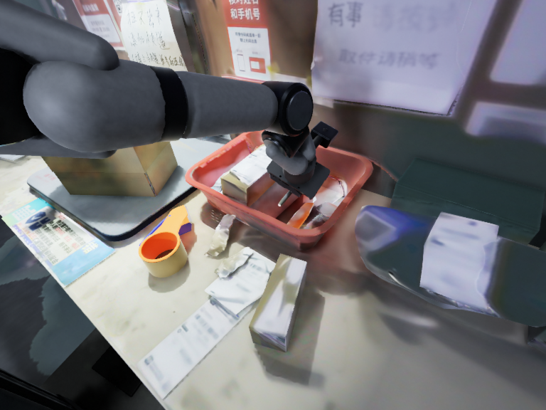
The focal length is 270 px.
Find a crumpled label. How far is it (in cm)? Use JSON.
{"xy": [237, 282], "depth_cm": 52.4}
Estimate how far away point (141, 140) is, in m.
0.227
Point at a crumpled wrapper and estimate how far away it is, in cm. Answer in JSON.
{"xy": [221, 233], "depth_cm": 60.5}
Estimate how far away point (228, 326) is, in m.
0.467
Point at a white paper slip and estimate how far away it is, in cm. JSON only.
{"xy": [202, 334], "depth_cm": 46.0}
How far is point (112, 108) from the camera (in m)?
0.193
